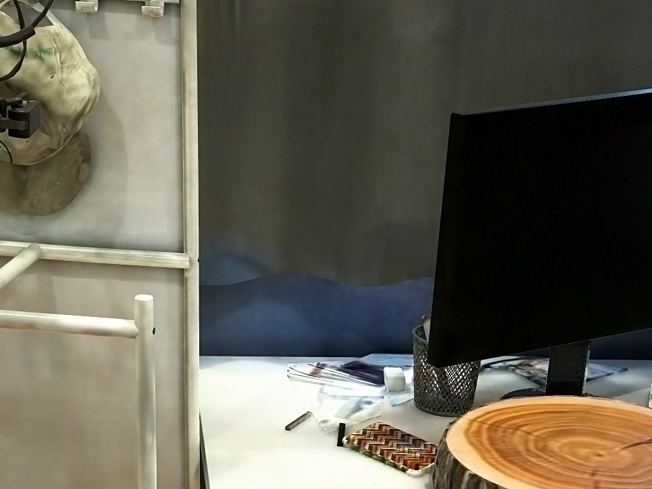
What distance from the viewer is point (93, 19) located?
2.04m

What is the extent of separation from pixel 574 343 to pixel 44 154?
2.567 ft

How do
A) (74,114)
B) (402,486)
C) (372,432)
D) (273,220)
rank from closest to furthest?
(74,114)
(402,486)
(372,432)
(273,220)

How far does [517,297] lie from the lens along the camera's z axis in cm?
225.3

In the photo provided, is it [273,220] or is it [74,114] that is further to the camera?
[273,220]

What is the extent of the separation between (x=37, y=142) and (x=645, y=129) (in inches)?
31.75

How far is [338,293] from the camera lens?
2.56 m

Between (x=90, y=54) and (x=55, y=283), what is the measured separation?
0.29 metres

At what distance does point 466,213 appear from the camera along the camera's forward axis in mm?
2154

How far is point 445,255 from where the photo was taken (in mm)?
2155

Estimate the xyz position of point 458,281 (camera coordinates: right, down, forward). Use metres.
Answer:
(0.160, 0.044, 2.176)

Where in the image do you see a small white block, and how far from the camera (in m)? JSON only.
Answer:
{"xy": [392, 380], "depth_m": 2.431}

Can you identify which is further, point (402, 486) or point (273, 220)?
point (273, 220)

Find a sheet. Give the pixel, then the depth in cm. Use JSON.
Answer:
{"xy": [334, 383], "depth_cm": 246.4}

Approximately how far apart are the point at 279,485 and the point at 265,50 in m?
0.59

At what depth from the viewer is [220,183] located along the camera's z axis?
236.5 centimetres

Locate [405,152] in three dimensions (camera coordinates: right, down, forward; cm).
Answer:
(10.6, -12.3, 240.6)

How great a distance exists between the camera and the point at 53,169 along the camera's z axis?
206.8 centimetres

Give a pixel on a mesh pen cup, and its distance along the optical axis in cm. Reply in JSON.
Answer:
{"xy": [434, 404], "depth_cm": 236.6}

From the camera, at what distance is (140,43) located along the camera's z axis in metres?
2.04
